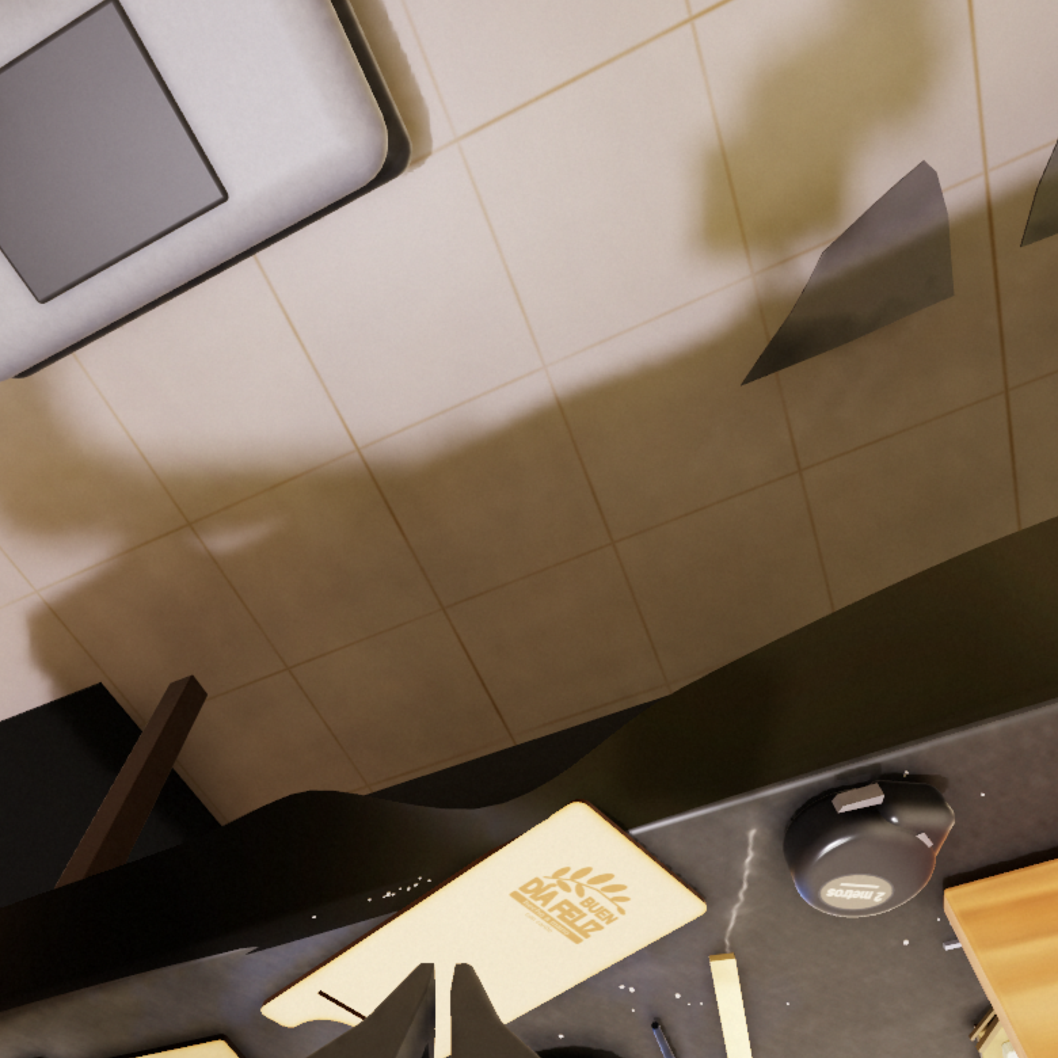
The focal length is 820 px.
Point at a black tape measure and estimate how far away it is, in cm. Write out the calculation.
Location: (874, 863)
Endpoints: (790, 875), (954, 820)
Apparent span = √((954 − 790)² + (875 − 820)²) = 173 px
True span ≈ 5.9 cm
Distance = focal length × true span / apparent span = 820 × 5.9 / 173 = 28.0 cm
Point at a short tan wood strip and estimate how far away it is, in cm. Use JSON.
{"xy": [738, 1032], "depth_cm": 37.6}
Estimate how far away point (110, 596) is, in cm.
110.2
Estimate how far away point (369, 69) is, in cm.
71.2
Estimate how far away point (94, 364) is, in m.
0.940
